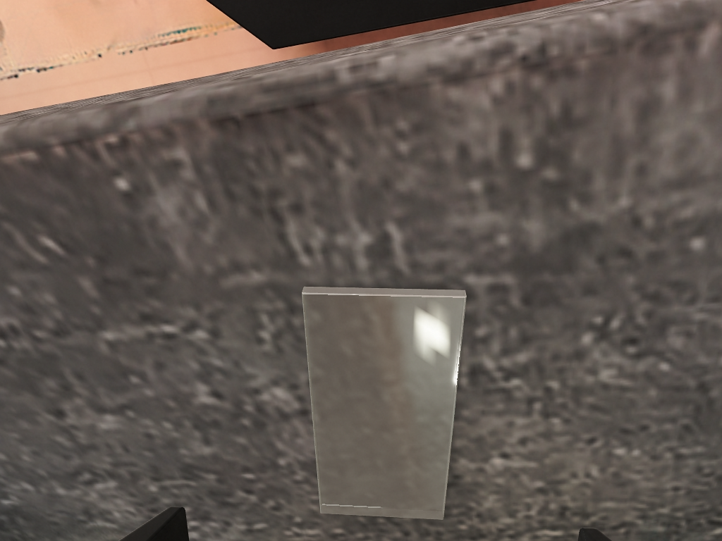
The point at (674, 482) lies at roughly 12.9cm from the camera.
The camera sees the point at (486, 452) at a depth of 12.9cm.
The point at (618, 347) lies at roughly 11.0cm from the camera.
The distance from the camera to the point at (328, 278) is 10.7cm.
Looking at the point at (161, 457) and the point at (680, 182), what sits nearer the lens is the point at (680, 182).
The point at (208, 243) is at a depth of 10.4cm.
